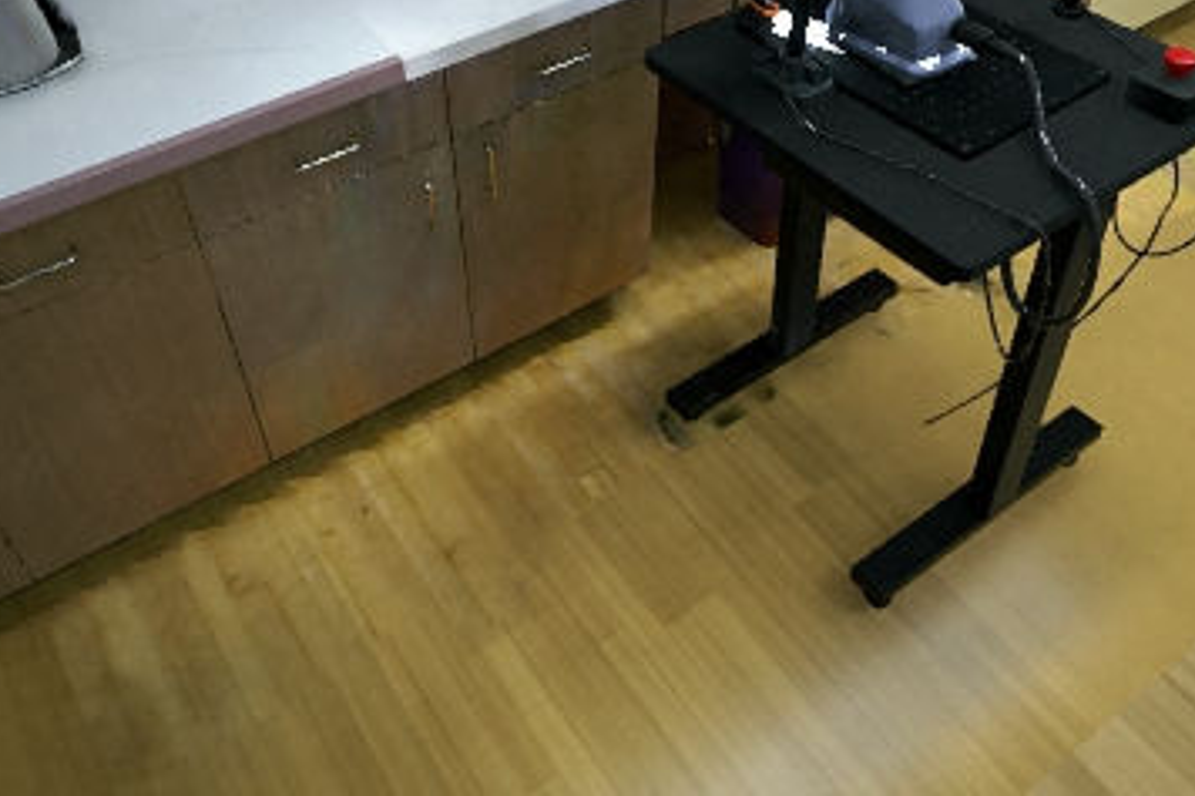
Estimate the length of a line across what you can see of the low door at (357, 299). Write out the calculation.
Actual size: about 42.6 cm
Edges: (234, 348), (462, 259)
Size in pixels = sqrt((462 - 234)^2 + (348 - 259)^2) = 245 px
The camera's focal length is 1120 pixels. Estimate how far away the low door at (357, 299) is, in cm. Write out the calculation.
Distance from the camera = focal length * actual size / size in pixels = 1120 * 42.6 / 245 = 194.7 cm
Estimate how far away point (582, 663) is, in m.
1.881
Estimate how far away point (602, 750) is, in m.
1.777
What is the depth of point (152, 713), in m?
1.831
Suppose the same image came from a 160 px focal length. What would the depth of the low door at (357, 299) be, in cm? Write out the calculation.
Distance from the camera = focal length * actual size / size in pixels = 160 * 42.6 / 245 = 27.8 cm
